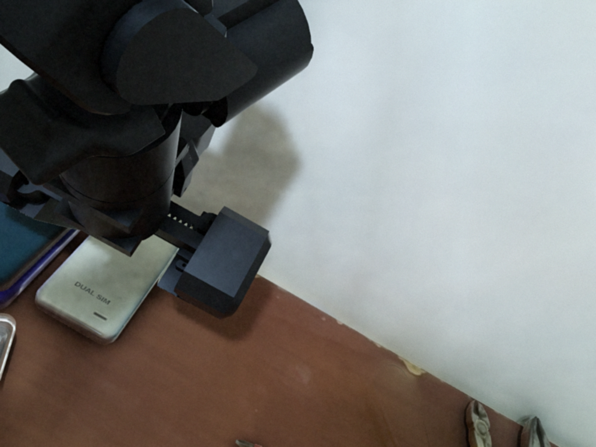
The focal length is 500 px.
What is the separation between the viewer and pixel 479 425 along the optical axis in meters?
0.43

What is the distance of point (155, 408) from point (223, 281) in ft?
0.38

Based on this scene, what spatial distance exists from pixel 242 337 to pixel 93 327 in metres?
0.12

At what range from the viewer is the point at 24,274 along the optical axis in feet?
1.15

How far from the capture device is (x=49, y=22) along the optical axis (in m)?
0.12

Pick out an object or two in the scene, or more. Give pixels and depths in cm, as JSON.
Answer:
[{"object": "blue purple phone", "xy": [36, 269], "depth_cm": 35.9}]

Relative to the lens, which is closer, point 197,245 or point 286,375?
point 197,245

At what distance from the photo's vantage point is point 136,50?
0.14 metres

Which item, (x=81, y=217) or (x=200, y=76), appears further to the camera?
(x=81, y=217)

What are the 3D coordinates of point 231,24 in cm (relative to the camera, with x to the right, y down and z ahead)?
(-2.9, -8.8, 22.0)

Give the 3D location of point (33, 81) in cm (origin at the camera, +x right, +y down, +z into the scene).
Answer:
(-9.5, -5.1, 17.9)

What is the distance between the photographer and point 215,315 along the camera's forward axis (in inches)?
12.21

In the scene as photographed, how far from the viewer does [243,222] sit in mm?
314

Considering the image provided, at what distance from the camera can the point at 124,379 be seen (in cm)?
34.5

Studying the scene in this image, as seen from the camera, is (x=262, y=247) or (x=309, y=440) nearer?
(x=262, y=247)

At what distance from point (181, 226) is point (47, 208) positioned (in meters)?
0.09

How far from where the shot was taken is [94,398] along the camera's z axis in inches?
12.94

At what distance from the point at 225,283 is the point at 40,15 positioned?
0.19 metres
